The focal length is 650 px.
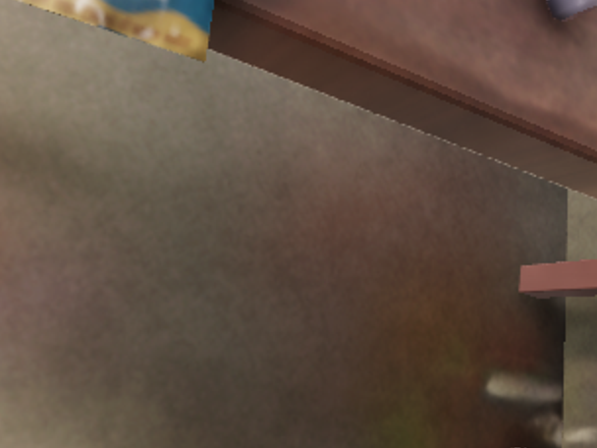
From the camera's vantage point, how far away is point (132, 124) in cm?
90.7

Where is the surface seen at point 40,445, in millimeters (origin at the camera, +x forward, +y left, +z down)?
(788, 325, 277)

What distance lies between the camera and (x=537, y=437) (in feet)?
3.955

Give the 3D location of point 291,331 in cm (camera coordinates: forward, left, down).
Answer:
(99.0, 1.4, 16.1)

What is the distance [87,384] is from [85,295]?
0.115 m

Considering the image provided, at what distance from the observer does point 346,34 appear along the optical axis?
197 mm

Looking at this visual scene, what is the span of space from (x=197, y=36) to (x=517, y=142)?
0.446 ft

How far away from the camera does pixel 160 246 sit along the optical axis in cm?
90.3

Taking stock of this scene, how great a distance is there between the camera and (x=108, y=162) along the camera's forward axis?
882 millimetres

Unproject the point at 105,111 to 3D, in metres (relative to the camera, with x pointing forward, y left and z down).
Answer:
(0.889, 0.273, -0.159)

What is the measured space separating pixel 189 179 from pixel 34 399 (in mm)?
366

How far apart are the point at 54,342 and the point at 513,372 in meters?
0.795

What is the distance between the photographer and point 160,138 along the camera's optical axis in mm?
925

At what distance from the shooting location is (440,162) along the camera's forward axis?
1.185 metres

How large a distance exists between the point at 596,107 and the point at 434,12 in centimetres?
7.5

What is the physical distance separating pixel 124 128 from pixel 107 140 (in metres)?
0.032

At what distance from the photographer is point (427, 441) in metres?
1.086

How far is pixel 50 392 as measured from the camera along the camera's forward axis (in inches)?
31.58
